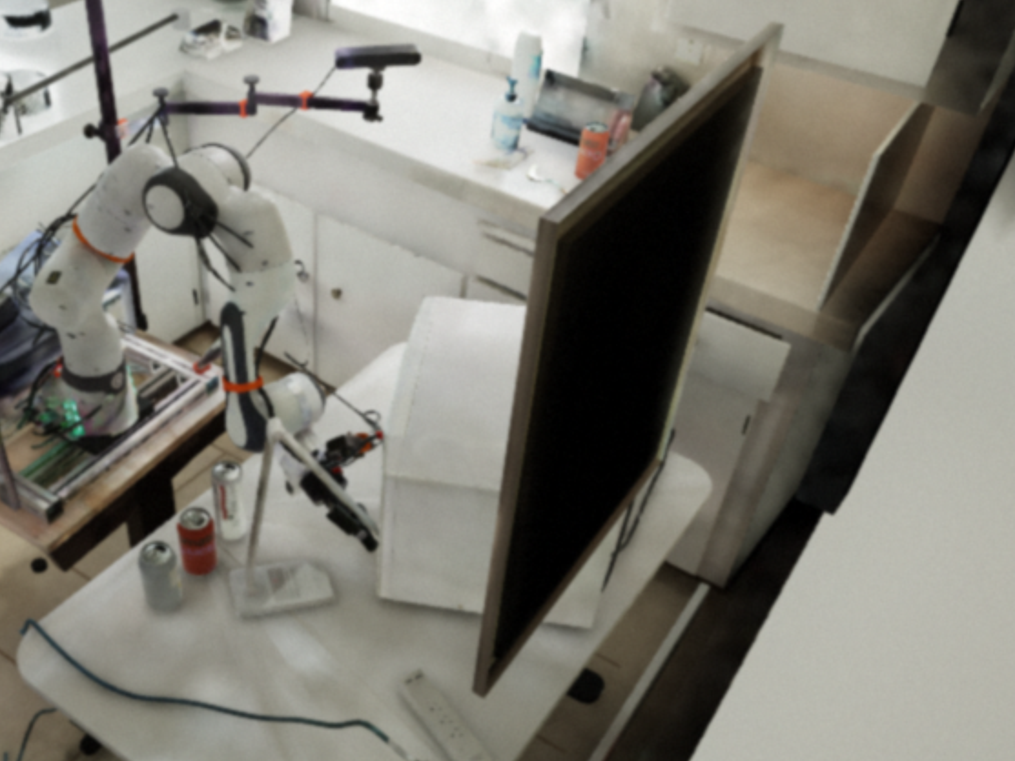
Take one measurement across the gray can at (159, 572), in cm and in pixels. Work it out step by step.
True size ~ 12.5 cm
Edges: (154, 541), (165, 609)
Size in the image = sqrt((165 - 154)**2 + (609 - 541)**2) = 69 px
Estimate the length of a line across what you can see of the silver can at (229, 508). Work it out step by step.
True size ~ 15.6 cm
Edges: (225, 460), (232, 540)
Size in the image = sqrt((232 - 225)**2 + (540 - 460)**2) = 80 px
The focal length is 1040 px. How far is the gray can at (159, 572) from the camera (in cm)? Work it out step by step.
Depth = focal length * true size / size in the image = 1040 * 12.5 / 69 = 188.4 cm
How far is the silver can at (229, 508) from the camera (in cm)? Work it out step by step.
Depth = focal length * true size / size in the image = 1040 * 15.6 / 80 = 202.8 cm
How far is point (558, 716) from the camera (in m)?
2.58
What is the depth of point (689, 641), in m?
2.76
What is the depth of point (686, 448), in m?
2.59
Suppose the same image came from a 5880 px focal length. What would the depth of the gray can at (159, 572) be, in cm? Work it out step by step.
Depth = focal length * true size / size in the image = 5880 * 12.5 / 69 = 1065.2 cm
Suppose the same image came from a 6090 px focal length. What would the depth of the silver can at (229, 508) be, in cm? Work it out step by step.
Depth = focal length * true size / size in the image = 6090 * 15.6 / 80 = 1187.5 cm
